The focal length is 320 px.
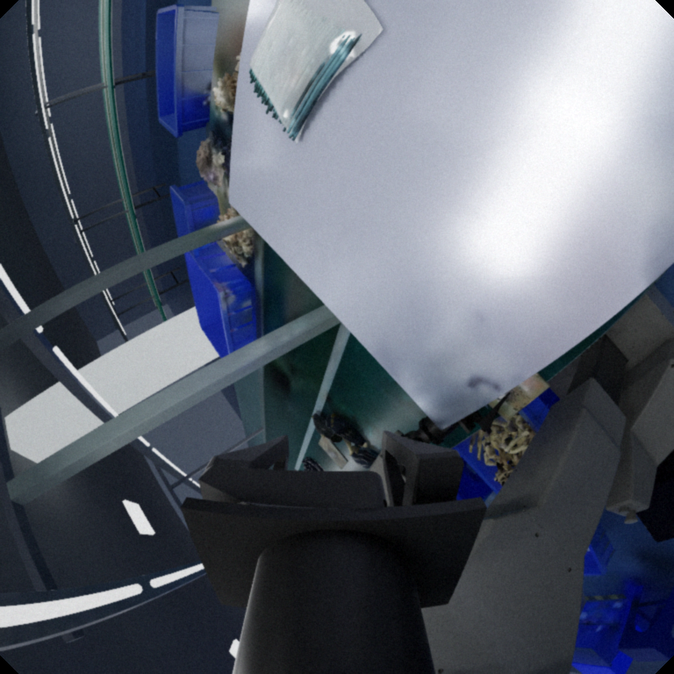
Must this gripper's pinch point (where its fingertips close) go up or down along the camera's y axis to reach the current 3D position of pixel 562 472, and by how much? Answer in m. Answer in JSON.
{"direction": "down", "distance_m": 0.165}

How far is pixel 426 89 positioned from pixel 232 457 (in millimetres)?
185

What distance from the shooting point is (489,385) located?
172 millimetres

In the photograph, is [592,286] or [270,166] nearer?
[592,286]

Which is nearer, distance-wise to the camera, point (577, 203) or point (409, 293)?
point (577, 203)

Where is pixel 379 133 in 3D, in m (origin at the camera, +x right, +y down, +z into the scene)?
(0.023, -0.108, 0.145)

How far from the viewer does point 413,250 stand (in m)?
0.170

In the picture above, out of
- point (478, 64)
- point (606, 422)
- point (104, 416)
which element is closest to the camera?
point (478, 64)

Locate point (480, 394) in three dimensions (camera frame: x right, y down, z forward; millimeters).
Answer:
(88, 35, 181)

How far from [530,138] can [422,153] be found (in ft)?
0.180

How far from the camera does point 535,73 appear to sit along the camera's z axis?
74 millimetres

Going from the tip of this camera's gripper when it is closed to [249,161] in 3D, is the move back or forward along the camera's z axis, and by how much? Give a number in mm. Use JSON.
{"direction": "forward", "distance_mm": 55}

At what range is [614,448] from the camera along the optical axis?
46.0cm

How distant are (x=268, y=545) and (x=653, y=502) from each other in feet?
3.799

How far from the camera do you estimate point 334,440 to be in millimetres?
1256

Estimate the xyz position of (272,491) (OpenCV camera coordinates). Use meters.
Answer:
(-0.023, 0.056, 0.105)

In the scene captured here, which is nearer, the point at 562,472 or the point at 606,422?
the point at 562,472

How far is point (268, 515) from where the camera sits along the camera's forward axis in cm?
8.9

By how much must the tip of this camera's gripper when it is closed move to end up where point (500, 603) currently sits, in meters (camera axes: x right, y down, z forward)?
(0.222, 0.294, 0.091)

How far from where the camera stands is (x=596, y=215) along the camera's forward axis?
8.7 cm

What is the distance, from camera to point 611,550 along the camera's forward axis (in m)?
0.947

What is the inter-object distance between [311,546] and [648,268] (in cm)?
15.3

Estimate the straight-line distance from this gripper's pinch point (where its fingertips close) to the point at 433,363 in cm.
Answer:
8.1

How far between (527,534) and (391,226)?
466 mm

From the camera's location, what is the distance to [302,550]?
8.1 cm

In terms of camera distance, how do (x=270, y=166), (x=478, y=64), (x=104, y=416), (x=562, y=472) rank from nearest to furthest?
(x=478, y=64) < (x=270, y=166) < (x=562, y=472) < (x=104, y=416)

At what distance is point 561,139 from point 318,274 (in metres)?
0.200
